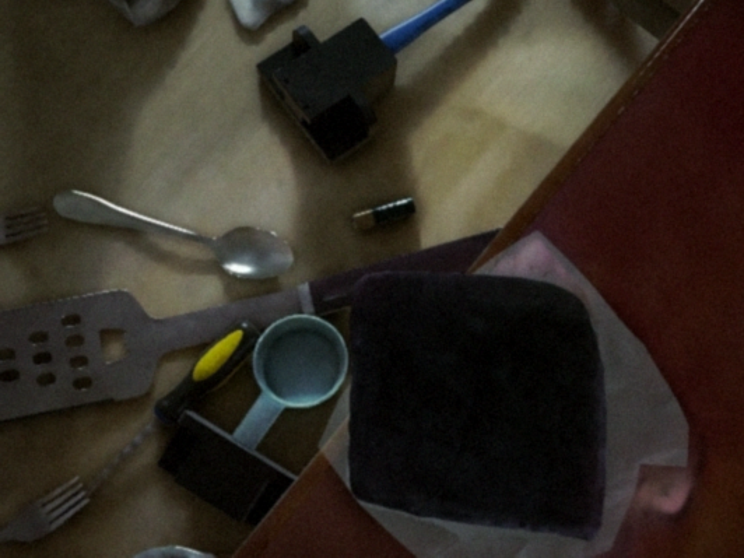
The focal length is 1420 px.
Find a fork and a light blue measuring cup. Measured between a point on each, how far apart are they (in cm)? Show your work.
Fork: at (38, 526), depth ≈ 105.0 cm
Light blue measuring cup: at (308, 348), depth ≈ 108.6 cm
Offset in the image plane ≈ 23.5 cm
Depth offset = 108.6 - 105.0 = 3.6 cm
Straight-line distance = √(offset in the image plane² + depth offset²) = √(23.5² + 3.6²) = 23.8 cm
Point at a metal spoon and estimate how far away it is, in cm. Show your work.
Position in the image: (234, 256)
Edge pixels: (53, 203), (292, 263)
Apparent span = √((292 - 53)² + (263 - 203)²) = 246 px
Actual span ≈ 19.3 cm
Distance = focal length × actual span / apparent span = 1420 × 19.3 / 246 = 111.4 cm
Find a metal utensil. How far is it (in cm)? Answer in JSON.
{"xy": [13, 223], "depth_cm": 109.6}
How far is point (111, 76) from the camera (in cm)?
113.4
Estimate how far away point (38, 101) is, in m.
1.126
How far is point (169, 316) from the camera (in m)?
1.095
